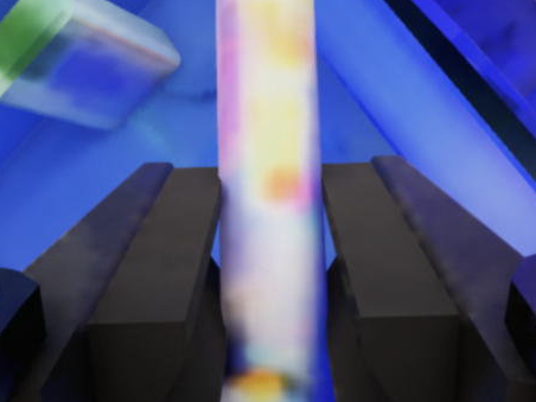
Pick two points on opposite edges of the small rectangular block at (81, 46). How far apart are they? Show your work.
Actual size ≈ 3.8 cm
Opposite edges: (46, 116), (106, 0)
Size in pixels = √((106 − 46)² + (116 − 0)²) = 131 px
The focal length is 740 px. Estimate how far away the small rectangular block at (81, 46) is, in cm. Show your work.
Depth = focal length × actual size / size in pixels = 740 × 3.8 / 131 = 21.5 cm
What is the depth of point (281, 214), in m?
0.094
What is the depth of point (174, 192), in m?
0.093
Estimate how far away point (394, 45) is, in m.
0.137
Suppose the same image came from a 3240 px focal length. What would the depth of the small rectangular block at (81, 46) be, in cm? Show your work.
Depth = focal length × actual size / size in pixels = 3240 × 3.8 / 131 = 94.0 cm
